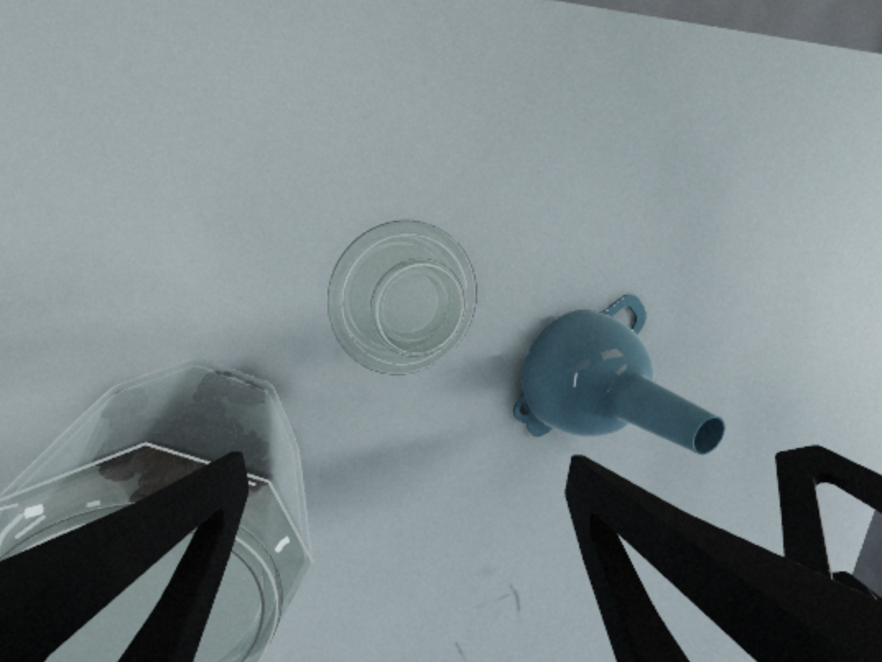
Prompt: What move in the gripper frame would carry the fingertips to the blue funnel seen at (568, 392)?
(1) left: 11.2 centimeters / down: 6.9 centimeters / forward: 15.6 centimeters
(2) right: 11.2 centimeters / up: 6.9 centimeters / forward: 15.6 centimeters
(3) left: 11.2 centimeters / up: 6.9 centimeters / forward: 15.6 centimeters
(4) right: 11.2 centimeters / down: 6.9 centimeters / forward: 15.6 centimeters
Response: (4) right: 11.2 centimeters / down: 6.9 centimeters / forward: 15.6 centimeters

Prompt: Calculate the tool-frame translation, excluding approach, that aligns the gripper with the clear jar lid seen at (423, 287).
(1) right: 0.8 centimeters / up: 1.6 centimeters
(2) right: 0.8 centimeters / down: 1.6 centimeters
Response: (1) right: 0.8 centimeters / up: 1.6 centimeters

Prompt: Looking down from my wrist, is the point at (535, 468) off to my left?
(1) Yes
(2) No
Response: (2) No

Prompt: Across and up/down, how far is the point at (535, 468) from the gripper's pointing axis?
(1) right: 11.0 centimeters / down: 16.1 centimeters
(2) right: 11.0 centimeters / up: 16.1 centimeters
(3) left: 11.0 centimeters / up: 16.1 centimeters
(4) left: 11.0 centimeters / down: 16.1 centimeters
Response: (1) right: 11.0 centimeters / down: 16.1 centimeters

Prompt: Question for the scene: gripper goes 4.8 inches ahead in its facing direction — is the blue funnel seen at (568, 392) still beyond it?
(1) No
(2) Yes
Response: (2) Yes

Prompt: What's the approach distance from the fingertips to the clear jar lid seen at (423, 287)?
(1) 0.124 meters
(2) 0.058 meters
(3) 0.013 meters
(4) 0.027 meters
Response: (1) 0.124 meters

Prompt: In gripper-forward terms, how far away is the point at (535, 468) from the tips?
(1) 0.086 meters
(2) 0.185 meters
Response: (2) 0.185 meters

